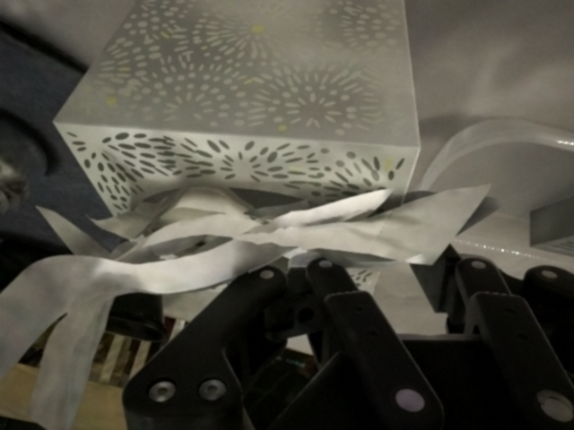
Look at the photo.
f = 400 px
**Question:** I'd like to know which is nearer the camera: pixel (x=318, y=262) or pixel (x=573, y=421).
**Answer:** pixel (x=573, y=421)

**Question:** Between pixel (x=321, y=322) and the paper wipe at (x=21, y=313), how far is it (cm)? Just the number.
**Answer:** 8.1

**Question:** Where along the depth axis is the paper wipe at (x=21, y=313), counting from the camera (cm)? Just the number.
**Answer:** 9.7

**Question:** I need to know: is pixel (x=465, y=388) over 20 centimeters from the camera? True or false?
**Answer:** false

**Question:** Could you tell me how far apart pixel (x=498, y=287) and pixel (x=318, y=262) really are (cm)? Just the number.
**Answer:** 5.2

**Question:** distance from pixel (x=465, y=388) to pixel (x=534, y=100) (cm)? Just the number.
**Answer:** 22.1

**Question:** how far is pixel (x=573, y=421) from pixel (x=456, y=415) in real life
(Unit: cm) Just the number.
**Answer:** 1.9

